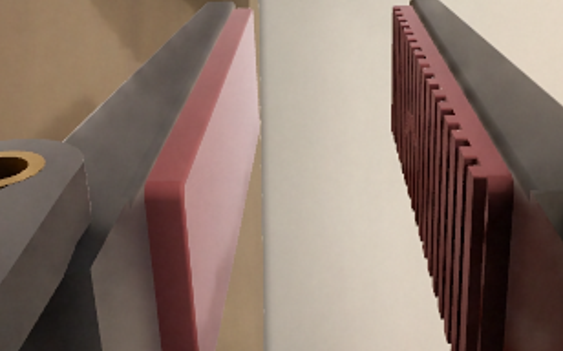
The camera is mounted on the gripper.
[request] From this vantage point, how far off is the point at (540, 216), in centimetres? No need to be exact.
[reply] 5 centimetres.
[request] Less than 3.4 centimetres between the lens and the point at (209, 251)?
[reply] No.
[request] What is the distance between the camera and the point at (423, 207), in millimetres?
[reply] 92 millimetres.
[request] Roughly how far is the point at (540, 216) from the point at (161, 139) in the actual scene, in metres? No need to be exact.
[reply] 0.03 metres.
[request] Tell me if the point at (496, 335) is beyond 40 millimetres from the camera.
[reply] Yes.
